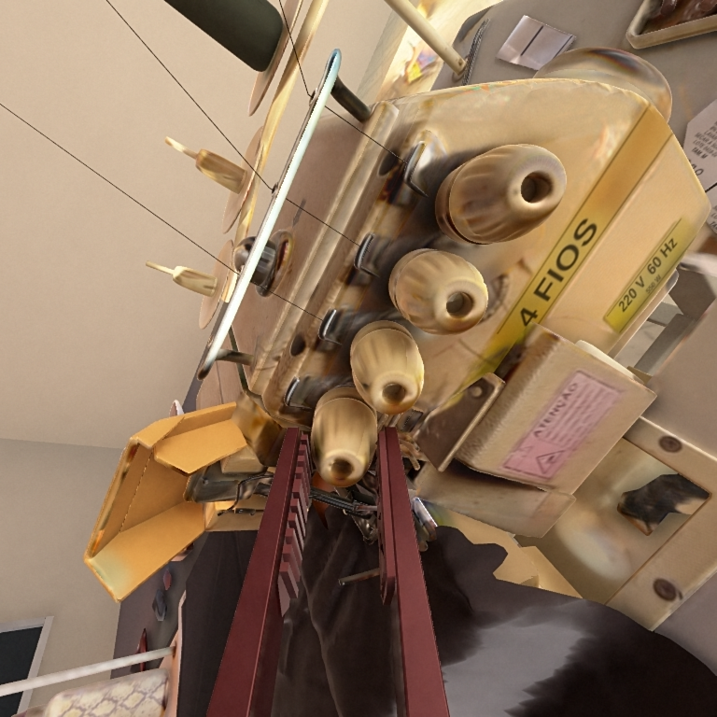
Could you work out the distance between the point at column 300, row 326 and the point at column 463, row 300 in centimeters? Straight line: 6.9 centimetres.
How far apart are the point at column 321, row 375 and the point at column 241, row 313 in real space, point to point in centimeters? Best guess: 7.9 centimetres.
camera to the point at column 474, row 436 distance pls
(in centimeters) 16.6 centimetres from the camera.
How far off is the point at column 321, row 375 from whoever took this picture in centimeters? It's 13.7 centimetres away.
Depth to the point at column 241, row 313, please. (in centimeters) Roughly 18.8 centimetres.
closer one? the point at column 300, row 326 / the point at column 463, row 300 That's the point at column 463, row 300.
